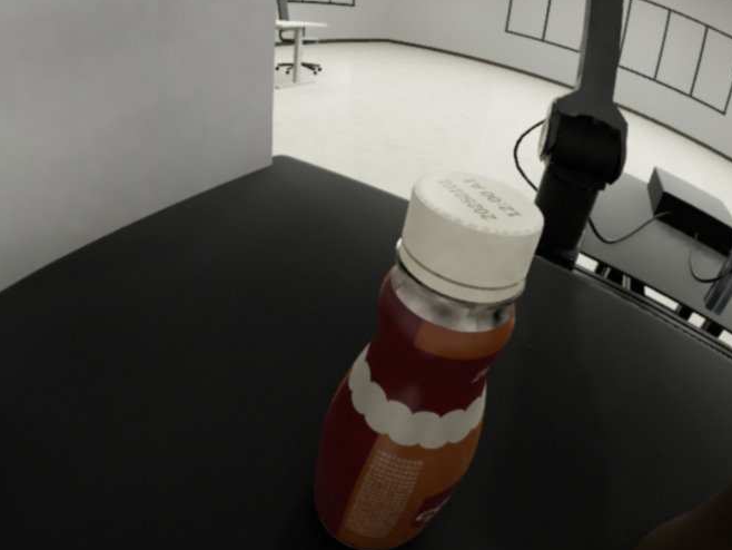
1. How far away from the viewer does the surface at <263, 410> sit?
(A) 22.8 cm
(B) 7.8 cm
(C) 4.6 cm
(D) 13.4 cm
(A)
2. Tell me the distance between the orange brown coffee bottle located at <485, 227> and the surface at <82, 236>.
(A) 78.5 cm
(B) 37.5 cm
(B)
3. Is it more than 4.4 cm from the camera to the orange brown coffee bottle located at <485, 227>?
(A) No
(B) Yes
(B)
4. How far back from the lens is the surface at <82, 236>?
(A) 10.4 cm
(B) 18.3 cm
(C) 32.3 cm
(C)
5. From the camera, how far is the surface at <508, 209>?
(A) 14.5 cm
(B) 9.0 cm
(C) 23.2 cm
(B)
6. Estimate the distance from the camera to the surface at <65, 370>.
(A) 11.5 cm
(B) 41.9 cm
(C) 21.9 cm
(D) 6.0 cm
(C)
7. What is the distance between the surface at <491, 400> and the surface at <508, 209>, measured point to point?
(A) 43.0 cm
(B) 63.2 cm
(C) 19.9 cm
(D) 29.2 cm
(C)
